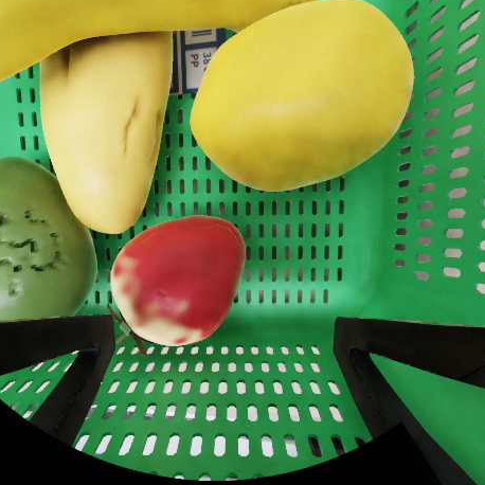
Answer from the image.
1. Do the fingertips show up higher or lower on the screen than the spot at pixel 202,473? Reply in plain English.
In the picture, the fingertips appear higher than the spot at pixel 202,473.
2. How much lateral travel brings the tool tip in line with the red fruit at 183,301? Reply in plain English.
Roughly 1.6 cm to the left for the red fruit at 183,301.
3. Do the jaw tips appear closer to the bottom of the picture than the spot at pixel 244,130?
Yes.
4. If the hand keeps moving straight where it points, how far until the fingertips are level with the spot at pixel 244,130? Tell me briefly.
Close to 1.0 cm.
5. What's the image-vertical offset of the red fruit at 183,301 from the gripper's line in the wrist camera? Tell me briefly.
0.9 cm up in the wrist view.
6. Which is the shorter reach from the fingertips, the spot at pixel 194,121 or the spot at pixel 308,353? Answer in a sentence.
The spot at pixel 308,353 — that one's closer.
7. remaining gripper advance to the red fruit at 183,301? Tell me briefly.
About 0.9 cm along the axis.
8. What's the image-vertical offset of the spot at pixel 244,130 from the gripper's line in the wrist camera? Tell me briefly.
Target offset 6.8 cm up.
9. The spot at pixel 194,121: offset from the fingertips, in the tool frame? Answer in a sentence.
The hand-frame displacement from the fingertips to the spot at pixel 194,121 is 1.2 cm to the left, 7.5 cm up and 2.6 cm forward.
